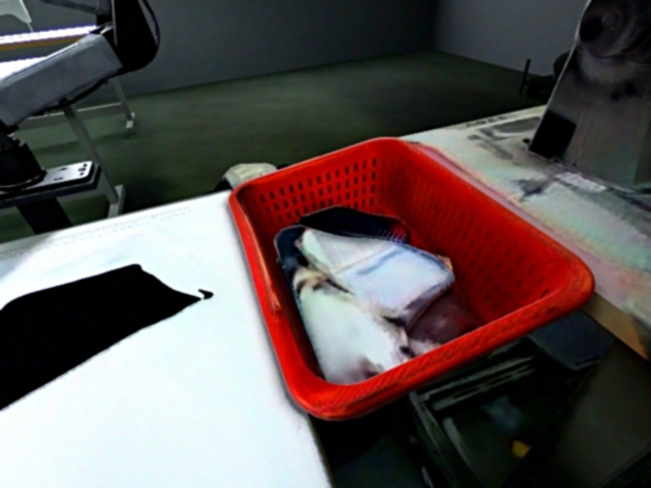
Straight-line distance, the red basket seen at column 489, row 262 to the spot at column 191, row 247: 366 mm.
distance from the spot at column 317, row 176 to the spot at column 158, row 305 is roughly 316 mm
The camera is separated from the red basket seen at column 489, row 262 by 422 mm.
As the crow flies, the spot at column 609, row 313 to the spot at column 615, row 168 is 222 mm.
